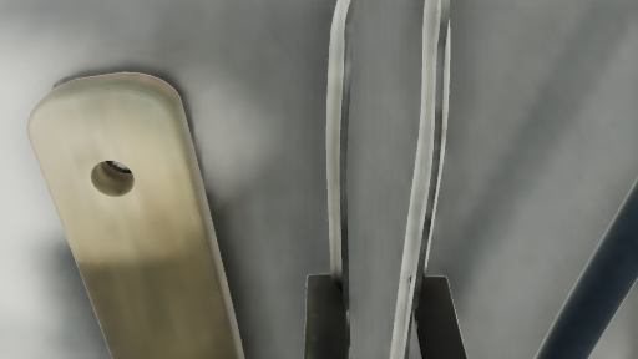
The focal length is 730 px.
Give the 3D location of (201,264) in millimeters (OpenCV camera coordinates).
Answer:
(-23, 17, 143)

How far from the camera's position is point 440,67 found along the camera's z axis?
0.101 m

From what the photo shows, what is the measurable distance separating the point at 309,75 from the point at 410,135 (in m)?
0.023

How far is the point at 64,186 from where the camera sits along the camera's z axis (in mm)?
133

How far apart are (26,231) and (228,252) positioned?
0.136 feet

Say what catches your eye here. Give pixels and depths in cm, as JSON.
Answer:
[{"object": "wooden spatula", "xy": [123, 224], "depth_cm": 13.7}]

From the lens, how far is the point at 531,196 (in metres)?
0.147

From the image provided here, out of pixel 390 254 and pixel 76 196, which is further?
pixel 390 254

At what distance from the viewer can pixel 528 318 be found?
16.3 cm

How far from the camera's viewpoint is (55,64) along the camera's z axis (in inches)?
5.21

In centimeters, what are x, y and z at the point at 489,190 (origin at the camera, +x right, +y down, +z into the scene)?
(3.4, 0.2, 14.7)

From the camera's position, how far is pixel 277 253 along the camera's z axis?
0.504 ft

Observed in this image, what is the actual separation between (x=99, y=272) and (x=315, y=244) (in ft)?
0.143

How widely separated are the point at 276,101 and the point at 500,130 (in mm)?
43

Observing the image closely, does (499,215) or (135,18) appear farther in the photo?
(499,215)

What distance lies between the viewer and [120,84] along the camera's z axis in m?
0.124

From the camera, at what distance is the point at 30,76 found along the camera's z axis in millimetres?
133
